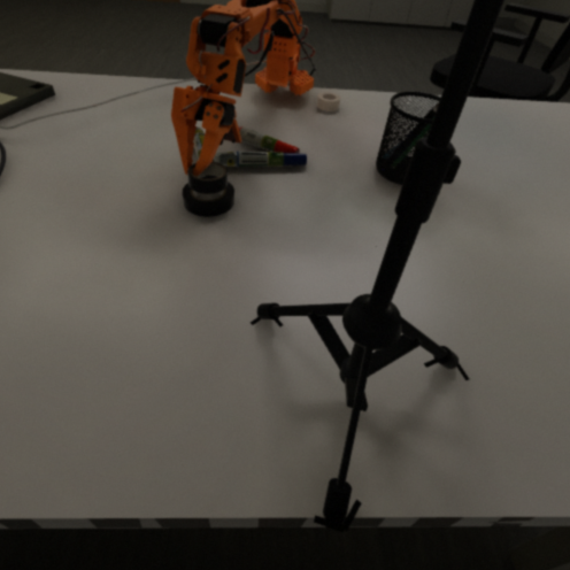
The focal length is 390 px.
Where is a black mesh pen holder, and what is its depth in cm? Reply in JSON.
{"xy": [398, 177], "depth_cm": 57.0}
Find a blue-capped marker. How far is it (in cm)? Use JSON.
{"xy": [233, 159], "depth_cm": 55.2}
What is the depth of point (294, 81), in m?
0.732
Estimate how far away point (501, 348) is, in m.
0.365
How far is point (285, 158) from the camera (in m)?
0.562
